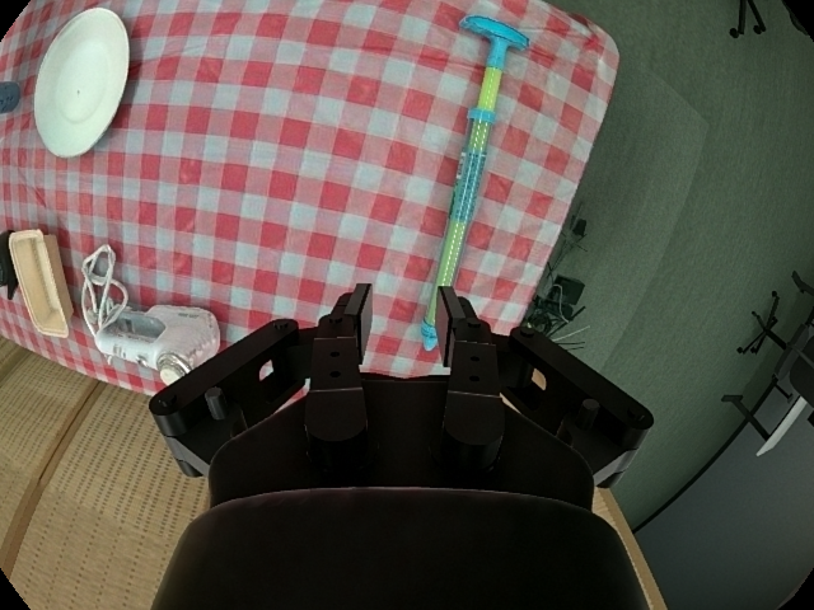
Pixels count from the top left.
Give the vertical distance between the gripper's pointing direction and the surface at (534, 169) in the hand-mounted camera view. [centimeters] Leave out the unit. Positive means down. -6.8
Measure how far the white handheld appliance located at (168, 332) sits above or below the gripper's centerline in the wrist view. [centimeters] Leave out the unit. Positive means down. 10.9
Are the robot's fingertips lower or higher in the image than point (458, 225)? Lower.
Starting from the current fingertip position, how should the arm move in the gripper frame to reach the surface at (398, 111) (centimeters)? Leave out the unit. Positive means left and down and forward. 0.7, -12.6, 23.2
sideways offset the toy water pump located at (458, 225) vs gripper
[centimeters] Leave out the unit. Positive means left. -5.8
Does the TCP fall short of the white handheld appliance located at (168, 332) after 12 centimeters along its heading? Yes.
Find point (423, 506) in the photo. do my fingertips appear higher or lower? Higher.
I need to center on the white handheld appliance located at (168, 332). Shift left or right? left
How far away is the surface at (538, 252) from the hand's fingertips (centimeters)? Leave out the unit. 32.0
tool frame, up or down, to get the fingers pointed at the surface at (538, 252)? down
